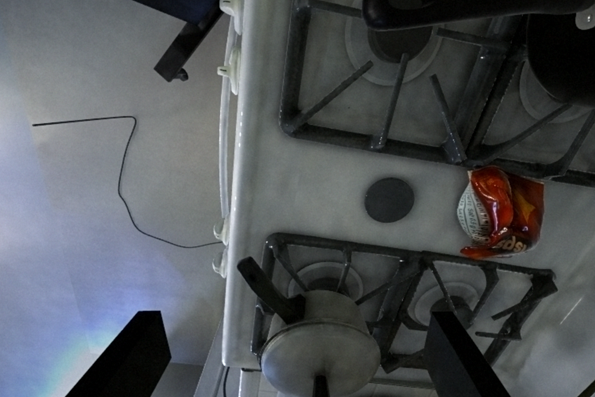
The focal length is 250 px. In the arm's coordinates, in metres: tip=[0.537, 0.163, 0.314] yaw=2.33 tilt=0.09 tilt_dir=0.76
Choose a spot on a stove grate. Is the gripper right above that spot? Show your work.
Stove grate: at (273, 245)
Where the gripper would land: (308, 144)
Error right in the image ~ -0.049 m
Error up in the image ~ -0.141 m
Image right, in the arm's axes = (cos(yaw), sin(yaw)) = (cos(2.33), sin(2.33)) = (-0.688, 0.725)
Image up, in the arm's axes = (-sin(yaw), cos(yaw)) = (-0.725, -0.688)
Move = error right * image right + error up * image up = -0.049 * (-0.688, 0.725) + (-0.141) * (-0.725, -0.688) = (0.136, 0.061) m
Goal = tip + move = (0.537, 0.163) + (0.136, 0.061) = (0.673, 0.224) m
Distance to move = sqrt(0.136**2 + 0.061**2) = 0.149 m
Lined up (within 0.02 m)? 0.149 >= 0.02, so no
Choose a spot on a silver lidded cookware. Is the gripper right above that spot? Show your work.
Silver lidded cookware: at (345, 363)
Where the gripper would land: (308, 144)
Error right in the image ~ 0.045 m
Error up in the image ~ -0.250 m
Image right, in the arm's axes = (cos(yaw), sin(yaw)) = (cos(2.33), sin(2.33)) = (-0.688, 0.725)
Image up, in the arm's axes = (-sin(yaw), cos(yaw)) = (-0.725, -0.688)
Move = error right * image right + error up * image up = 0.045 * (-0.688, 0.725) + (-0.250) * (-0.725, -0.688) = (0.150, 0.205) m
Goal = tip + move = (0.537, 0.163) + (0.150, 0.205) = (0.687, 0.368) m
Distance to move = sqrt(0.150**2 + 0.205**2) = 0.254 m
Lined up (within 0.02 m)? 0.254 >= 0.02, so no
